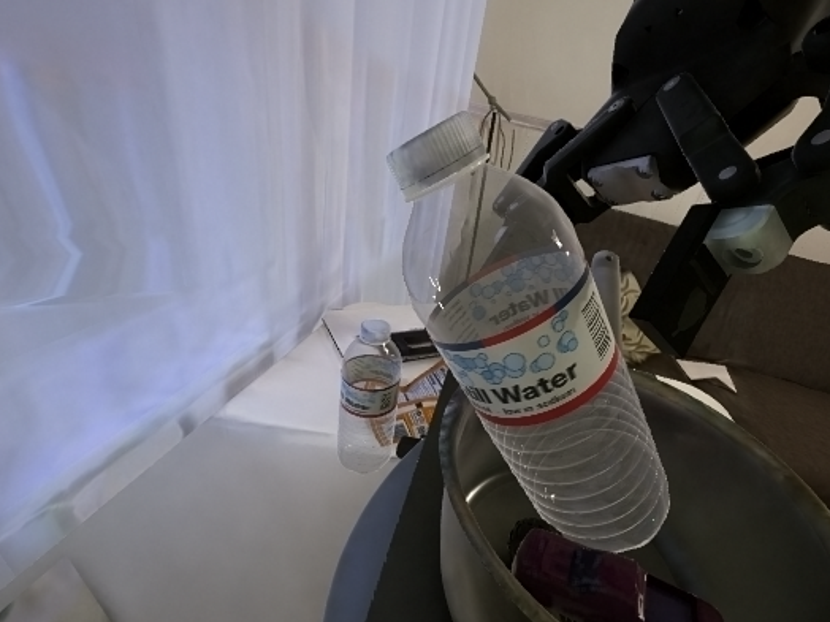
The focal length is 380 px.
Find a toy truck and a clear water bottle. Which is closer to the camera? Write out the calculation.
Toy truck: pixel (609, 595), depth ≈ 13.3 cm
Clear water bottle: pixel (460, 249), depth ≈ 10.9 cm
Depths: 10.9 < 13.3
Closer: clear water bottle
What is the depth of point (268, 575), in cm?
34.9
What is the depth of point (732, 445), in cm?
18.4
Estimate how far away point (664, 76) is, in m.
0.15
